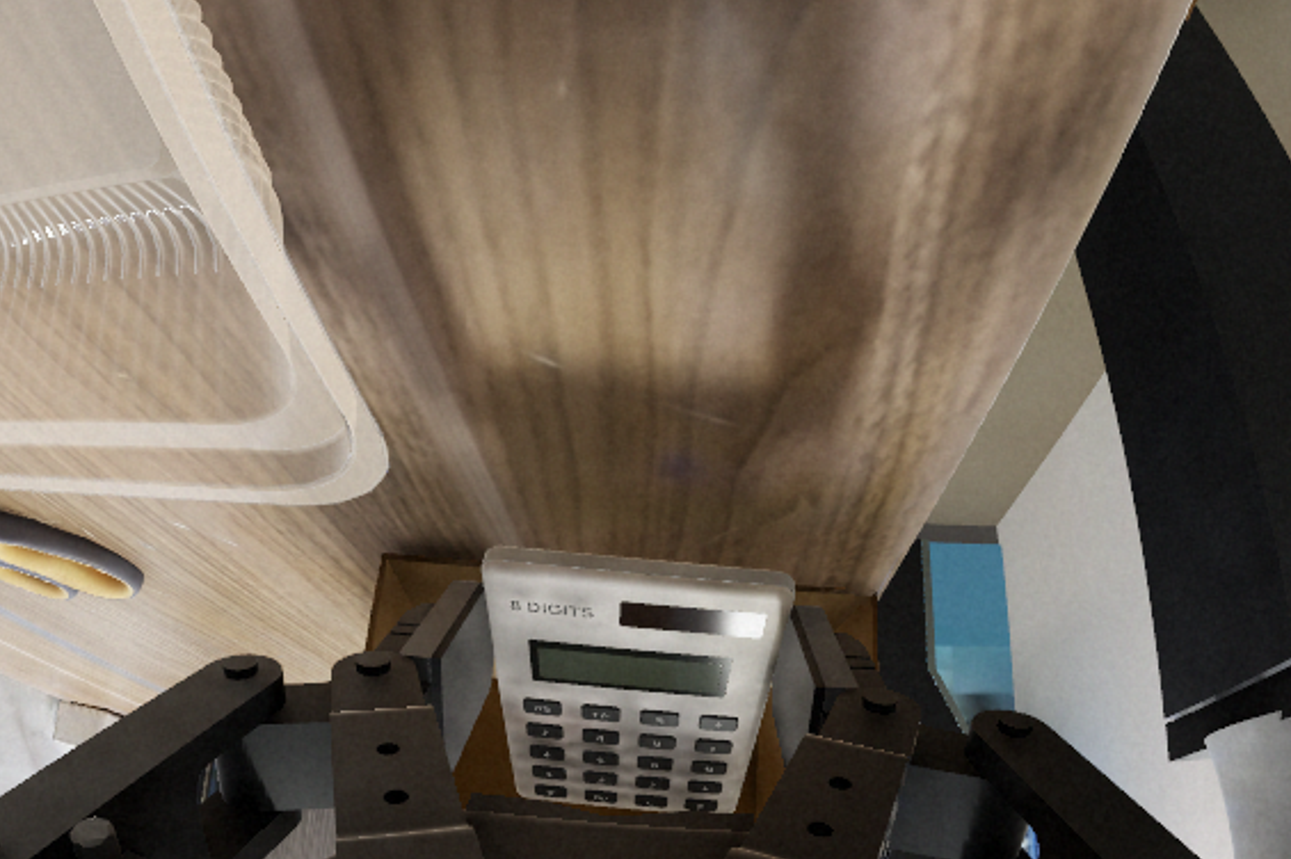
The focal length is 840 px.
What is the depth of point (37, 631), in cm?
41.3
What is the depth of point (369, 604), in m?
0.30
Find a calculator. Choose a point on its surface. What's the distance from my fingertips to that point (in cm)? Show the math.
Where the fingertips would meet: at (633, 649), depth ≈ 15.3 cm
Calculator: at (645, 697), depth ≈ 16.5 cm
Forward = object depth - fingertip depth = 16.5 - 15.3 = 1.2 cm
Right of the fingertips ≈ 0.2 cm
Down from the fingertips ≈ 1.2 cm
Distance = sqrt(forward^2 + right^2 + down^2) = sqrt(1.2^2 + 0.2^2 + 1.2^2) = 1.7 cm
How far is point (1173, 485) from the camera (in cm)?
46.2
